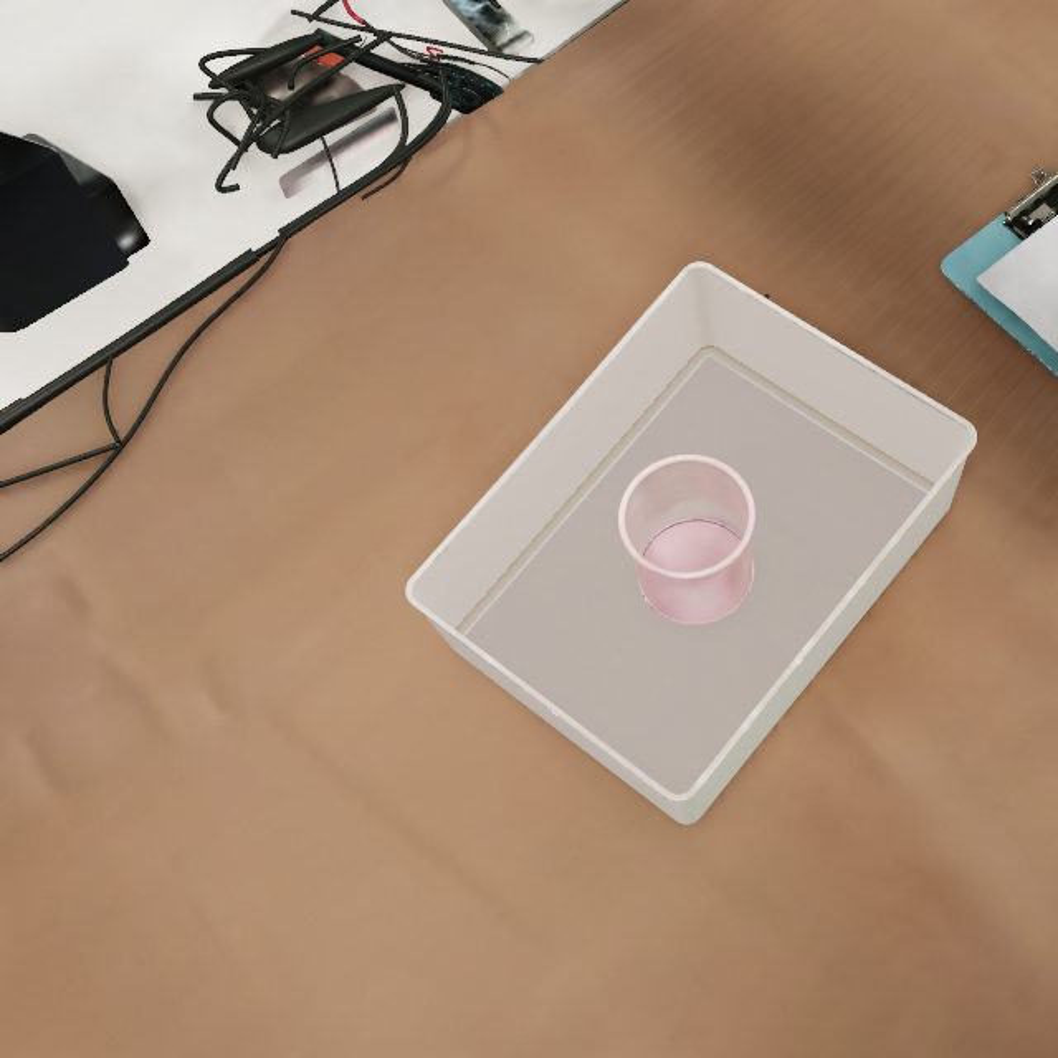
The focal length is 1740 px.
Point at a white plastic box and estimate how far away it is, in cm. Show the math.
Position in the image: (511, 590)
Edge pixels: (540, 716), (841, 344)
Span in pixels = √((841 - 540)² + (716 - 344)²) = 479 px
Actual span ≈ 33.4 cm
Depth = focal length · actual span / span in pixels = 1740 · 33.4 / 479 = 121.3 cm
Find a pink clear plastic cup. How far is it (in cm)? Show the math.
Position in the image: (710, 562)
Edge pixels: (621, 540), (752, 540)
Span in pixels = 752 - 621 = 131 px
Actual span ≈ 8.6 cm
Depth = focal length · actual span / span in pixels = 1740 · 8.6 / 131 = 114.2 cm
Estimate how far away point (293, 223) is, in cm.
141.2
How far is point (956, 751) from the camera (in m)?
1.157
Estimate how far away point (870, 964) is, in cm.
110.8
